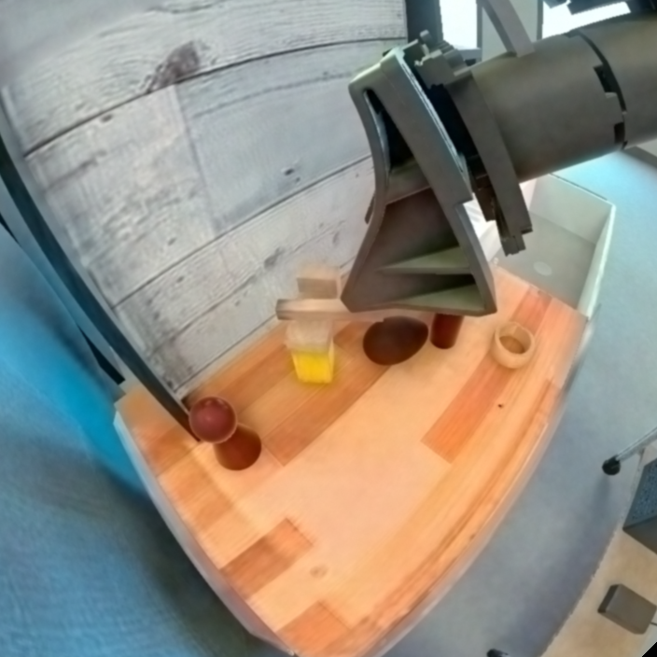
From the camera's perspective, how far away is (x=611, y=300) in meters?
0.970

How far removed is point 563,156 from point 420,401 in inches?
8.12

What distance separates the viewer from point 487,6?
0.079 metres

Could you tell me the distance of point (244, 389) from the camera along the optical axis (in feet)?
0.927

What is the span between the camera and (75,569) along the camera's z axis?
0.133 metres

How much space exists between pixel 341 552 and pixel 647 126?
0.280 m

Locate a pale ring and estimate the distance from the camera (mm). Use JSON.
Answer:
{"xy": [505, 327], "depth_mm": 282}

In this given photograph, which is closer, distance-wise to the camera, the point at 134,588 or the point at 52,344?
the point at 134,588

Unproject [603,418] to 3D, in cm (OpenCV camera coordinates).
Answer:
(77.2, 27.0, 72.0)

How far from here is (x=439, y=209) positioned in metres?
0.117

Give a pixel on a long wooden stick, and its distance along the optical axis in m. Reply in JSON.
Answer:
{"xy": [315, 311], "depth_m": 0.219}

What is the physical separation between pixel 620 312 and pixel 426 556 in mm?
1264

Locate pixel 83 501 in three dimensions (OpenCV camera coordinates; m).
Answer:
(-0.194, 0.148, 0.202)

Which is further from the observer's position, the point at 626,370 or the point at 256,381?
the point at 626,370

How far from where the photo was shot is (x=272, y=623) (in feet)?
0.536

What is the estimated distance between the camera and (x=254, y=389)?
0.282 m

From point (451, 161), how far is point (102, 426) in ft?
1.565

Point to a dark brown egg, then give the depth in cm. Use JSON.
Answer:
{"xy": [404, 329], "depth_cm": 26.2}

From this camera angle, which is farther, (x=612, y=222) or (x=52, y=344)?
(x=612, y=222)

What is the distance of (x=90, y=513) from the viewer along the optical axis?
0.654 ft
